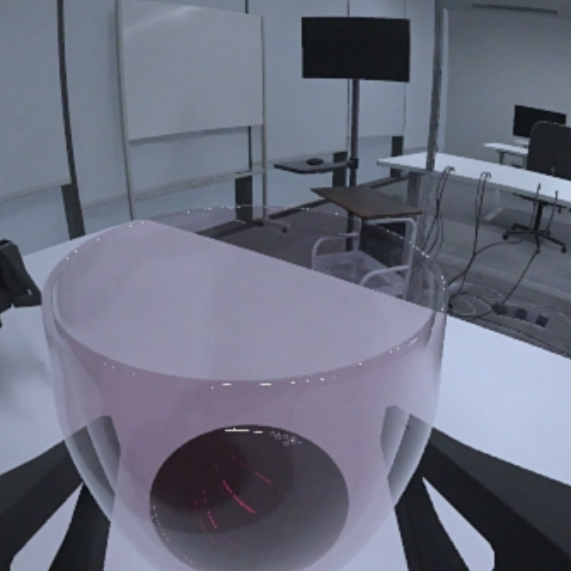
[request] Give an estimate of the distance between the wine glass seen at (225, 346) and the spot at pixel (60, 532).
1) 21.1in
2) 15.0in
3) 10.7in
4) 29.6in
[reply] 3
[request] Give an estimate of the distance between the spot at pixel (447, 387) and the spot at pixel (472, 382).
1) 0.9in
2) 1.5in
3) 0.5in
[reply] 2
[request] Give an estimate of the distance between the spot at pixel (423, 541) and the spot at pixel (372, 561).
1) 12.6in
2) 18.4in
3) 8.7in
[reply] 3
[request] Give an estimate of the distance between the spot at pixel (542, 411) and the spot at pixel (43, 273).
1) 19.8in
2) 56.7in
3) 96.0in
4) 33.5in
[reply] 4
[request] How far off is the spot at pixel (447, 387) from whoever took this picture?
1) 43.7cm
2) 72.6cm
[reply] 1
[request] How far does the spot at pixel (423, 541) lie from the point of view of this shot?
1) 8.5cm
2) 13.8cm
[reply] 1
